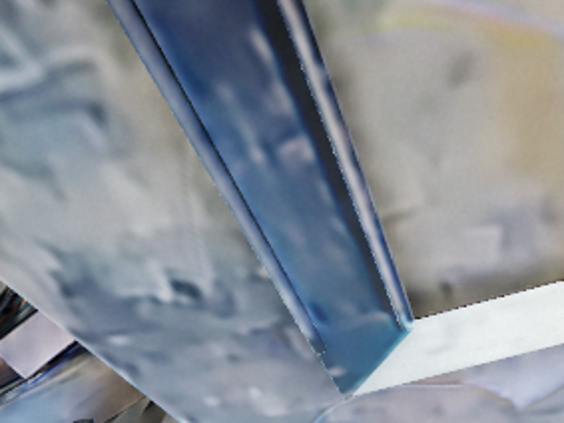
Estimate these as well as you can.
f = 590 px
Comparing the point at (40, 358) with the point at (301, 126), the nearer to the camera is the point at (301, 126).
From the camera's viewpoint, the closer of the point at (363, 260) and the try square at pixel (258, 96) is the try square at pixel (258, 96).
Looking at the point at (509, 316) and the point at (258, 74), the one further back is the point at (509, 316).
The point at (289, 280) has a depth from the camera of 12.7 cm.
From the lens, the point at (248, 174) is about 10.7 cm away.
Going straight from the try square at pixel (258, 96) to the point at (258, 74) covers 0.4 cm.
